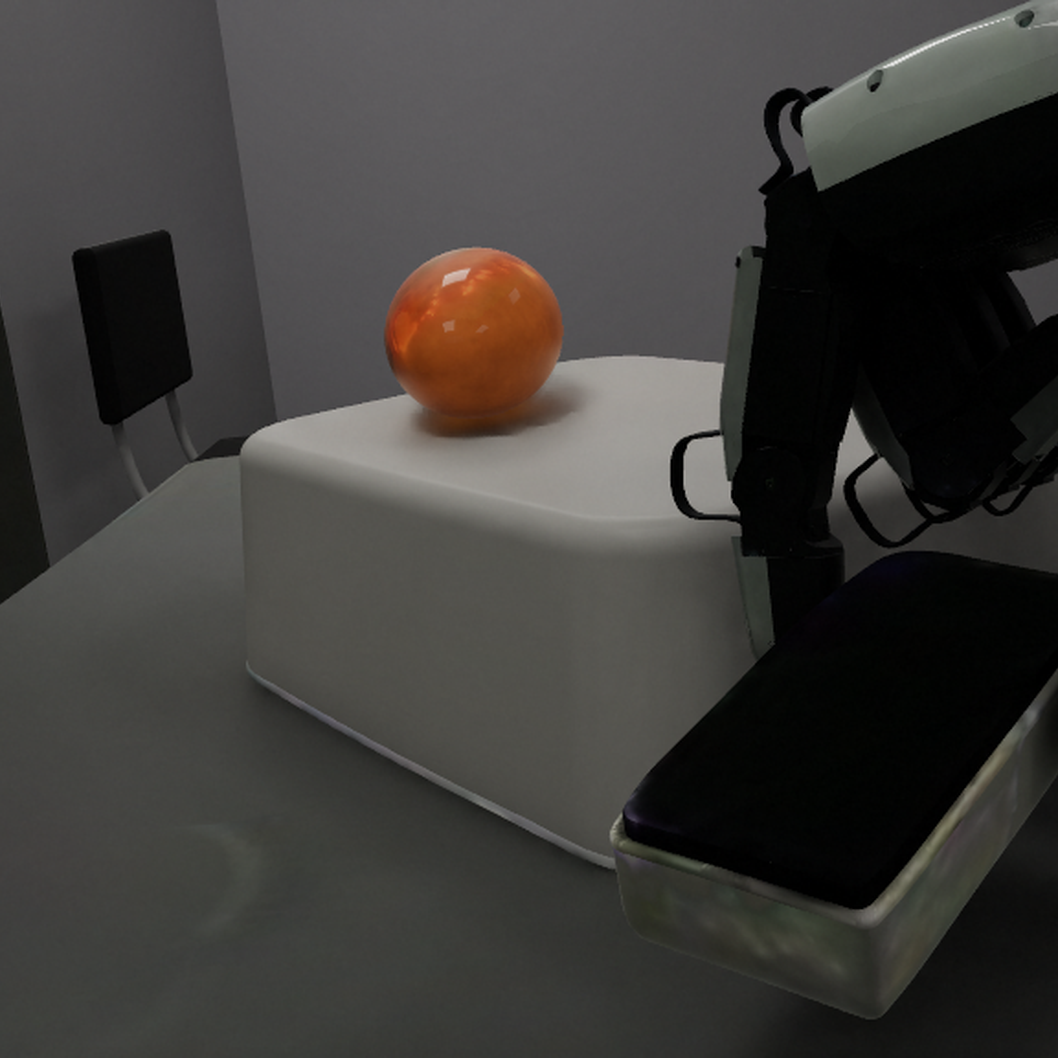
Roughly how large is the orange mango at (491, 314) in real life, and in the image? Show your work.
Actual size ≈ 6.3 cm
Edge pixels: (410, 396), (536, 270)
Size in pixels = sqrt((536 - 410)^2 + (396 - 270)^2) = 178 px
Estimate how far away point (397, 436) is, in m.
0.528
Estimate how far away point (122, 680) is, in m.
0.592
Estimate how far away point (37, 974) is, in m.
0.379
